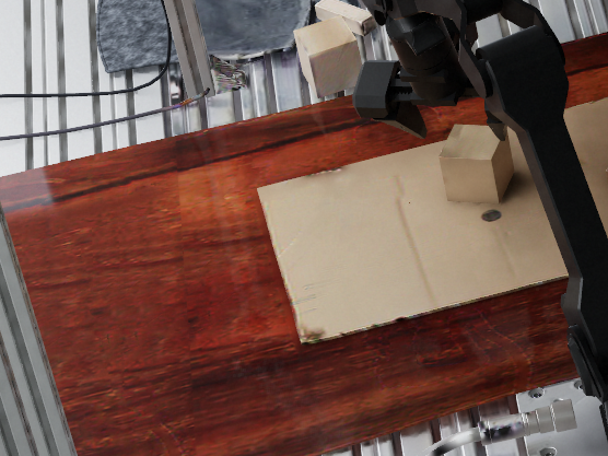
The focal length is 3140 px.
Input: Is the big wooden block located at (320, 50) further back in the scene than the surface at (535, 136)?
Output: yes
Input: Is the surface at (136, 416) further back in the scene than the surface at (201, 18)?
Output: no
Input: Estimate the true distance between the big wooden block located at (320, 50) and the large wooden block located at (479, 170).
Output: 0.31 metres
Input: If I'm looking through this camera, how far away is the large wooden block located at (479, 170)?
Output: 3.33 metres
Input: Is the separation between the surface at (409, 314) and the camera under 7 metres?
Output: yes
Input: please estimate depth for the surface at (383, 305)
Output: 3.25 metres
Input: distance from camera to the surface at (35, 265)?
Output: 3.43 metres
